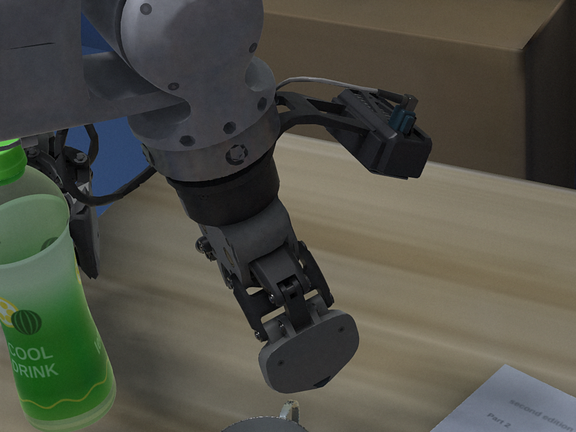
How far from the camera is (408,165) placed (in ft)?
2.501

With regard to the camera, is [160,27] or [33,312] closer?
[160,27]

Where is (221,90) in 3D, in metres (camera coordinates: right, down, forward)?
(-0.033, -0.062, 0.647)

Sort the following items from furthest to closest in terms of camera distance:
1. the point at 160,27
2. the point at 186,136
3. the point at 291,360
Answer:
the point at 291,360
the point at 186,136
the point at 160,27

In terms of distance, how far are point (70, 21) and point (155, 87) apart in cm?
7.3

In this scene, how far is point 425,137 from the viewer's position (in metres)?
0.762

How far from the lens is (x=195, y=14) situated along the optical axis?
24.02 inches

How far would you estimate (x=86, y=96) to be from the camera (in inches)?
24.52

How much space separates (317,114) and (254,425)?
27.2 cm

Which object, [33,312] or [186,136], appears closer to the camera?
[186,136]

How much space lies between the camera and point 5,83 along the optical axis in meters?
0.589

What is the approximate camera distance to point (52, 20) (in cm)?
58.6

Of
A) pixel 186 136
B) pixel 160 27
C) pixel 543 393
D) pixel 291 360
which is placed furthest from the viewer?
pixel 543 393

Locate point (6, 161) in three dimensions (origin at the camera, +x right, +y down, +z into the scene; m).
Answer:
(-0.164, -0.032, 0.758)

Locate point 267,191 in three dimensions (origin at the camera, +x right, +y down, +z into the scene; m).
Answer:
(-0.012, -0.014, 0.717)

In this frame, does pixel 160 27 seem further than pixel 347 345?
No

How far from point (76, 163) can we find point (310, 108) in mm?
188

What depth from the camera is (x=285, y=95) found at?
0.753 m

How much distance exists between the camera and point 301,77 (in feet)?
2.401

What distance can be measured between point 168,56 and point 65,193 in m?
0.236

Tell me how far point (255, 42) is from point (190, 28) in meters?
0.040

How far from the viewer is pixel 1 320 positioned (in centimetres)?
81.6

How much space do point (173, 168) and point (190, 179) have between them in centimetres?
1.1
